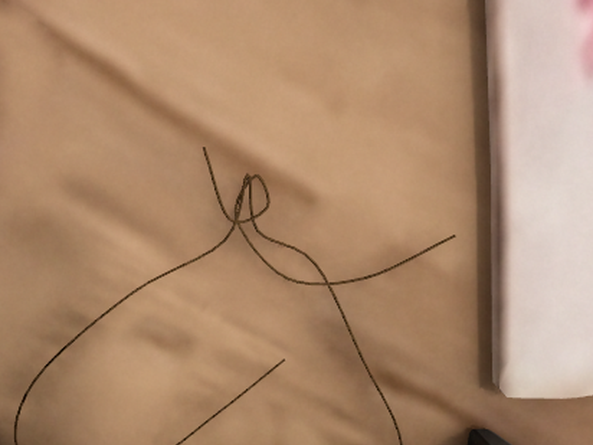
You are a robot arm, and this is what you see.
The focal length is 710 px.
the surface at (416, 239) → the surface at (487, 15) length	31mm.
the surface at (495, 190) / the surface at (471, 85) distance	14mm.
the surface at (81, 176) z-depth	91mm.
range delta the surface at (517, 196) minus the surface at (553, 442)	-25mm.
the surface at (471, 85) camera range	90mm.
